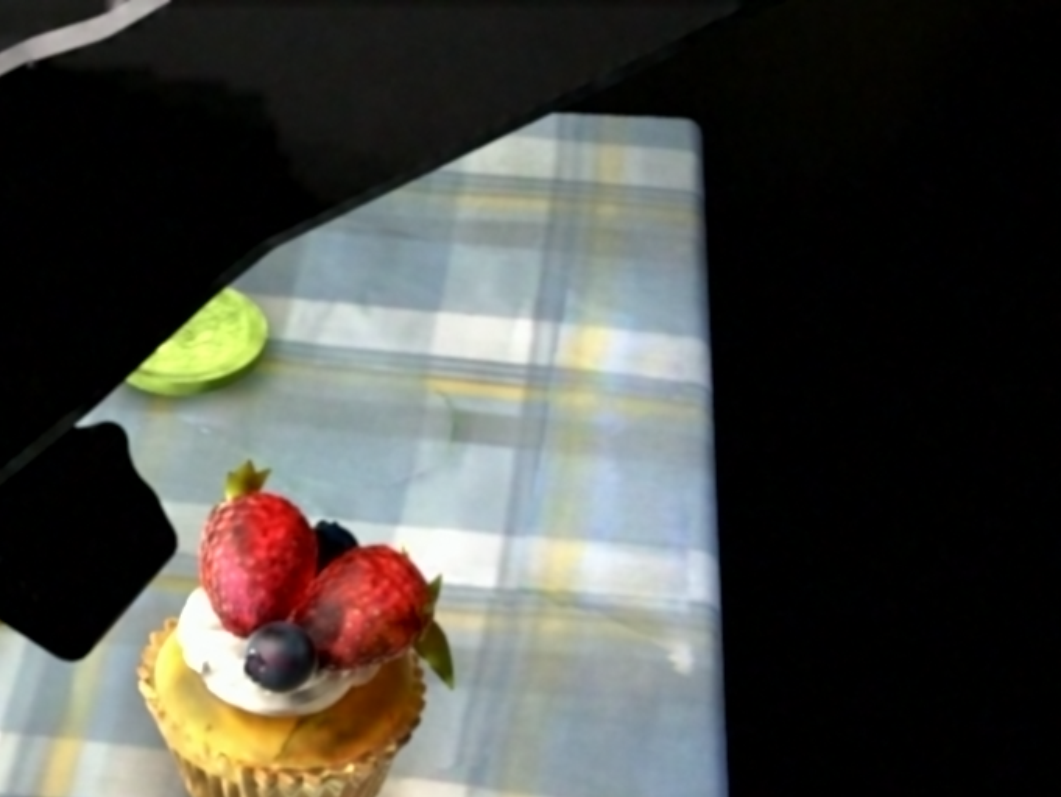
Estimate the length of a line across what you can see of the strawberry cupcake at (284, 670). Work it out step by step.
Actual size: about 5.7 cm
Opposite edges: (183, 613), (409, 741)
Apparent size = sqrt((409 - 183)^2 + (741 - 613)^2) = 260 px
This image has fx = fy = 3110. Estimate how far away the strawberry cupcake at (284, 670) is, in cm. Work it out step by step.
Distance from the camera = focal length * actual size / apparent size = 3110 * 5.7 / 260 = 68.2 cm
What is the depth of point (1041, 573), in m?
1.54
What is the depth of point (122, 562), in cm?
46.4
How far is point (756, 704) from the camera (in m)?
1.59
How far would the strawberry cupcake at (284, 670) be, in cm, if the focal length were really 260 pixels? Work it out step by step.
Distance from the camera = focal length * actual size / apparent size = 260 * 5.7 / 260 = 5.7 cm
